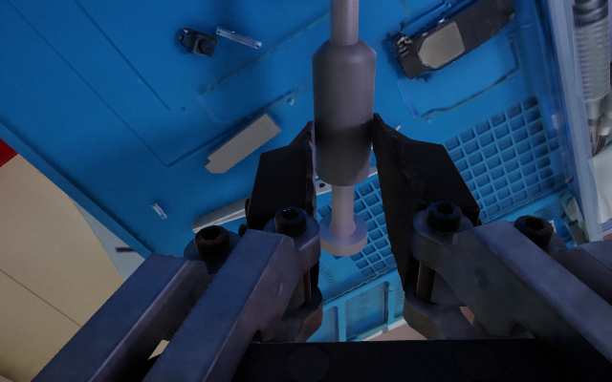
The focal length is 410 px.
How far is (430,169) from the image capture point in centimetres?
8.7

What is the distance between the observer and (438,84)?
0.602 feet

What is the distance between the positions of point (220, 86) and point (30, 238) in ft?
2.303

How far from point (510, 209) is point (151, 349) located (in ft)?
0.754

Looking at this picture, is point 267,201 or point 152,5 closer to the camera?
point 267,201

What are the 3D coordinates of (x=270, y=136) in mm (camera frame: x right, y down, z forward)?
(-16, -24, 180)

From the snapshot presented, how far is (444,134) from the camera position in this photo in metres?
0.199

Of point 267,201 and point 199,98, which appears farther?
point 199,98

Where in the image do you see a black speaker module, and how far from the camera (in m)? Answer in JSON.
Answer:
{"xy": [481, 15], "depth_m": 0.163}

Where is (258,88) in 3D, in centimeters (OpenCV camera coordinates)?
(-2.0, -4.3, 17.3)

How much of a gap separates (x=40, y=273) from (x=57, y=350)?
0.223 meters

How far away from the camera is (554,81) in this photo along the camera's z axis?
0.191 meters

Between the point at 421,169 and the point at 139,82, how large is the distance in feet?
0.413

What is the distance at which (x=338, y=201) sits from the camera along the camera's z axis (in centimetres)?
14.1

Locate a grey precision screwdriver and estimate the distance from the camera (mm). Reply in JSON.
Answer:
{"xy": [344, 55], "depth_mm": 107}

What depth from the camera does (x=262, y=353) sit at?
0.161 ft

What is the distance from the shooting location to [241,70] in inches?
6.58

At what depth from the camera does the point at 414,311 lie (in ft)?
0.251

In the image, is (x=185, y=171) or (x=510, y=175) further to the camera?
(x=510, y=175)
